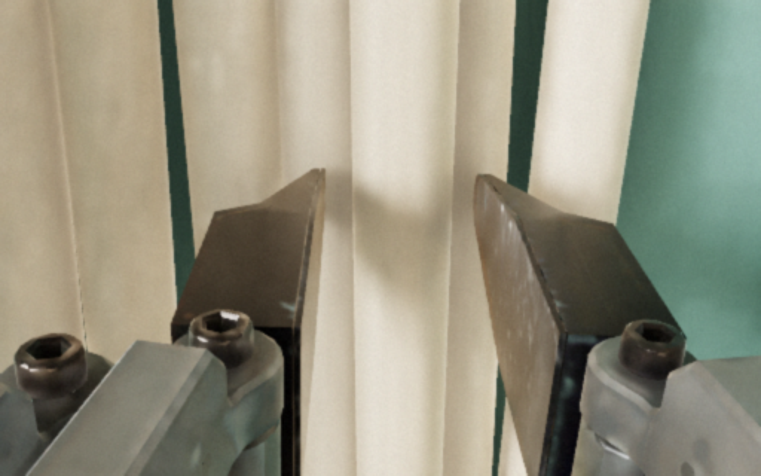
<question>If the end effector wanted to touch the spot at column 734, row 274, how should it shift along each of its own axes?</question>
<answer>right 6.9 cm, then down 2.9 cm, then forward 2.4 cm</answer>
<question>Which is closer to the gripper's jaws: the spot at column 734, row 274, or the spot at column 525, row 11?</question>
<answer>the spot at column 525, row 11</answer>
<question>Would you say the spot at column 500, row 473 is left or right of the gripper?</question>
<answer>right</answer>
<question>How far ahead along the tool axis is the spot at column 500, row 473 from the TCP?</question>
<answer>approximately 0.8 cm</answer>
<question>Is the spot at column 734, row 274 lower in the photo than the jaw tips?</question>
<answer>yes</answer>
